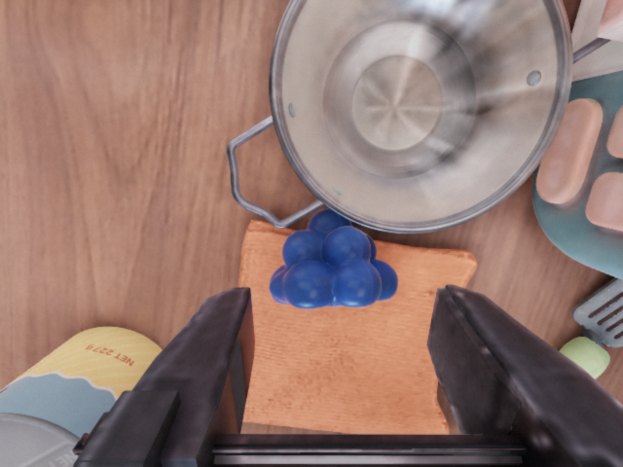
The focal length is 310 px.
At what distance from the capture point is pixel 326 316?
5.72 inches

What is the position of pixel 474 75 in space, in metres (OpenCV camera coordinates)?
(0.064, -0.063, 0.123)

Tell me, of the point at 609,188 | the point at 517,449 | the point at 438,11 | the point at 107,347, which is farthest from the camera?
the point at 107,347

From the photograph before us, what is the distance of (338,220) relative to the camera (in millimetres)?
113

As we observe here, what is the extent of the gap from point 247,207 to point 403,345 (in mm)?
99

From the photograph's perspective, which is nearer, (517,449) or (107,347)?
(517,449)

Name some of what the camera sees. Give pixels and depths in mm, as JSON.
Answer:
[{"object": "blue fruit", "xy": [319, 261], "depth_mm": 105}, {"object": "silver pot", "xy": [418, 124], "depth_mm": 131}]

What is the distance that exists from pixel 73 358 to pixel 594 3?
0.799ft

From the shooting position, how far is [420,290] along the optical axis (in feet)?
0.47

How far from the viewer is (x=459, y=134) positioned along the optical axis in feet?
0.42

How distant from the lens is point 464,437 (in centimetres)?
5.5

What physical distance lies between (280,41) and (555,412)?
11.3cm

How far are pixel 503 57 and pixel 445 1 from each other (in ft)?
0.10

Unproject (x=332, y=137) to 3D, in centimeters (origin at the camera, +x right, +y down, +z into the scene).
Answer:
(0.9, -4.0, 12.9)

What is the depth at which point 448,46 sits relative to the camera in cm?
12.2

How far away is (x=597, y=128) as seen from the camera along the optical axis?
0.341 feet

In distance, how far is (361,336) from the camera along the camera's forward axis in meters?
0.15

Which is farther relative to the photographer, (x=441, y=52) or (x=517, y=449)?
(x=441, y=52)
